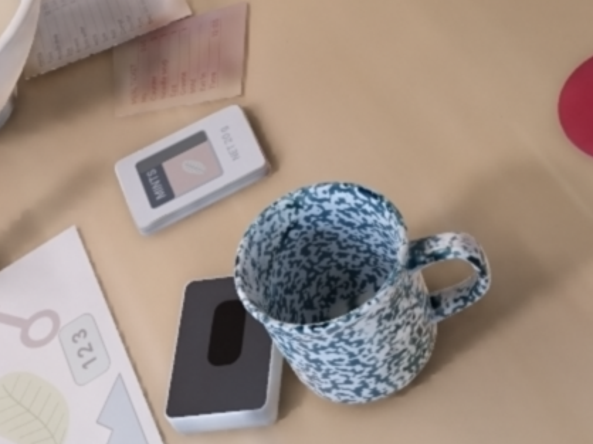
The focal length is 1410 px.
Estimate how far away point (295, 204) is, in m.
0.744
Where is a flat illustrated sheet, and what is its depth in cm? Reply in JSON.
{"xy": [31, 366], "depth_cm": 81.6}
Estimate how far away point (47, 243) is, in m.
0.877
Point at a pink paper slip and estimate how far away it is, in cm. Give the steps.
Pixel: (217, 54)
Edge pixels: (113, 70), (243, 48)
Size in pixels = √((243 - 113)² + (70 - 48)²) = 132 px
True size ≈ 9.4 cm
Distance from the camera = focal length · true size / size in pixels = 1410 · 9.4 / 132 = 100.4 cm
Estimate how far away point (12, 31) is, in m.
0.867
